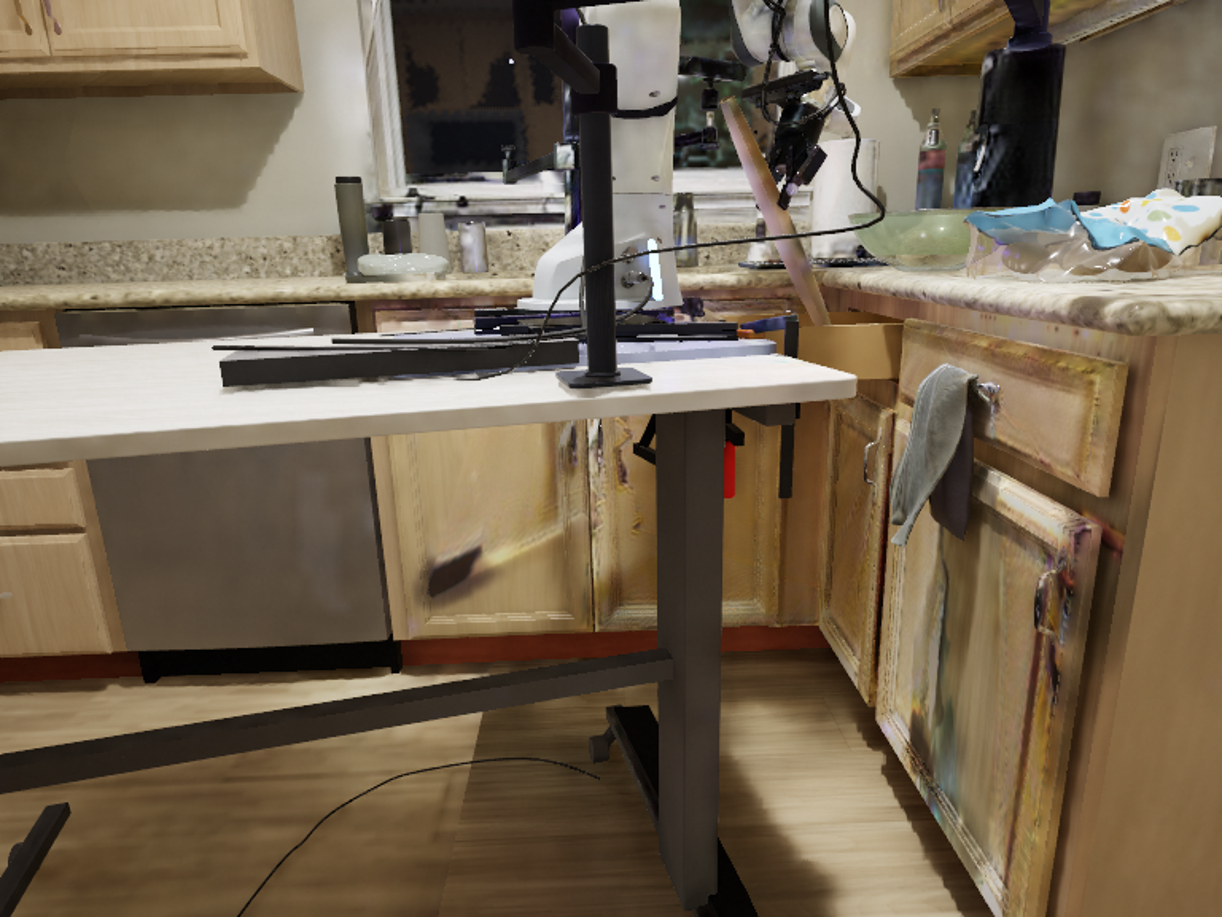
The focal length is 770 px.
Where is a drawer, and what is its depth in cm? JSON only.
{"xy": [1074, 444], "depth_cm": 79.8}
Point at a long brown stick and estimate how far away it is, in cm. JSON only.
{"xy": [748, 142], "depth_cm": 121.4}
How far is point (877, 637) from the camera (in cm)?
142.5
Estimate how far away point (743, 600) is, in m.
1.767
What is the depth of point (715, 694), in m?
0.978
